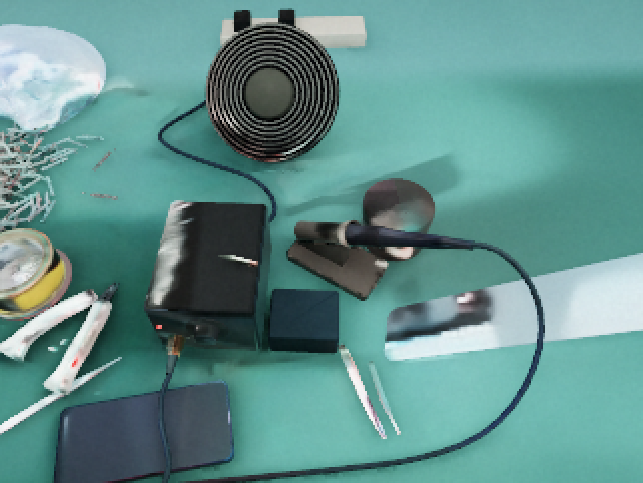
I need the width of the black desk fan. Measure in cm. A rough figure will do. Leave out the unit.
18
What's the depth of the black desk fan in this frame (cm)? A rough figure will do. Leave out the unit.
67
For a 6 cm opening, is the black soldering station narrow enough? (yes/no)
no
Give me the range from the camera to the black soldering station. Measure in cm. A rough figure will do. Leave out the unit.
49
